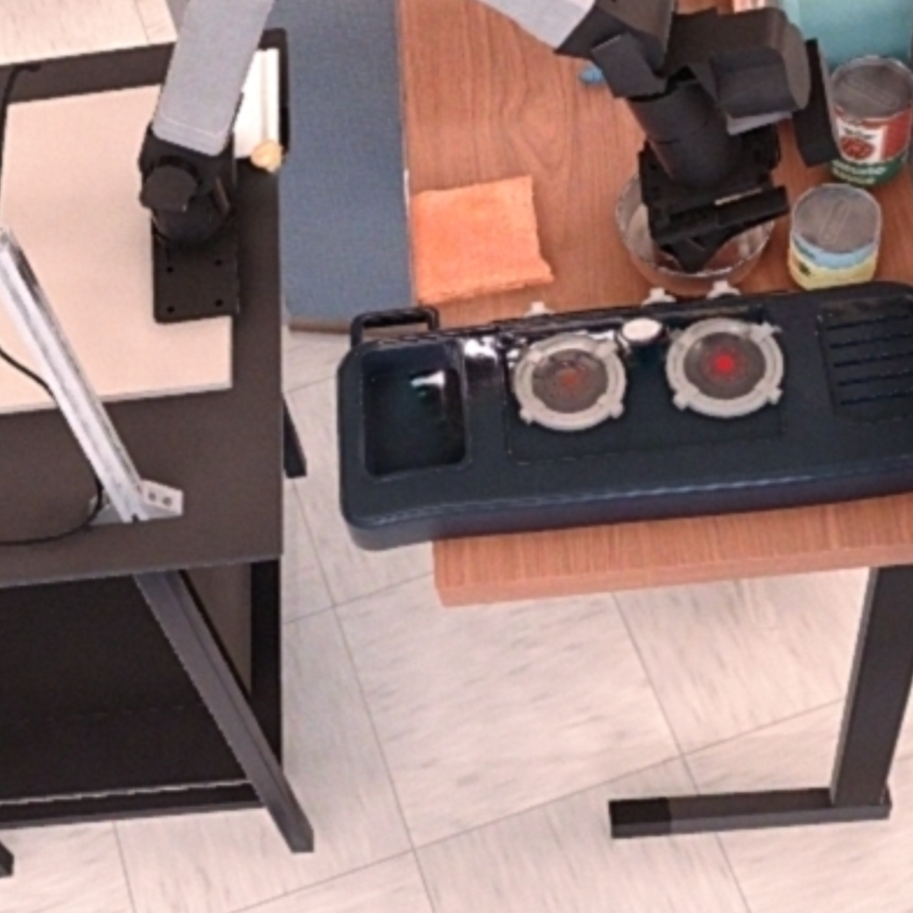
Query: 0.044 metres wide hole, the orange cloth pass or not
Result: No
Query: What's the distance from my viewpoint to the black toy stove? Answer in a sentence.
Result: The distance from the camera to the black toy stove is 1.33 metres.
